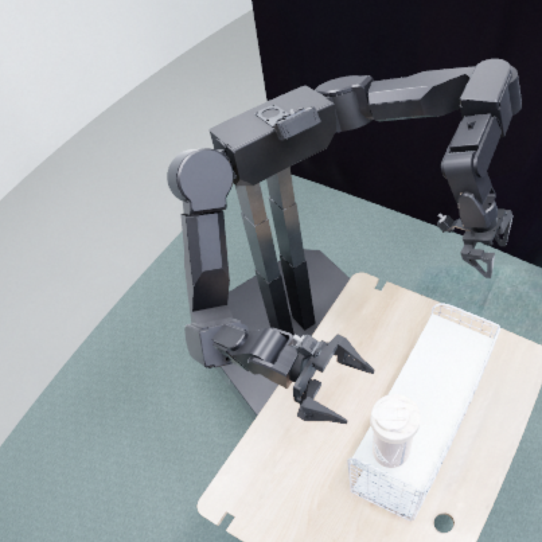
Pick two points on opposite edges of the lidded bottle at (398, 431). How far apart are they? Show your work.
Actual size: about 7.3 cm
Endpoints: (372, 431), (418, 431)
Size in pixels = 418 - 372 = 46 px
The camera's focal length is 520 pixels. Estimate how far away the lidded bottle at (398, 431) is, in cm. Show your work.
Distance = focal length * actual size / size in pixels = 520 * 7.3 / 46 = 82.5 cm
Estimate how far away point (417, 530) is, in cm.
106.0
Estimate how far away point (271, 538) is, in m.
1.07
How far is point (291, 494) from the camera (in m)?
1.13
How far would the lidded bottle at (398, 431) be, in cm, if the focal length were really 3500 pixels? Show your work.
Distance = focal length * actual size / size in pixels = 3500 * 7.3 / 46 = 555.4 cm
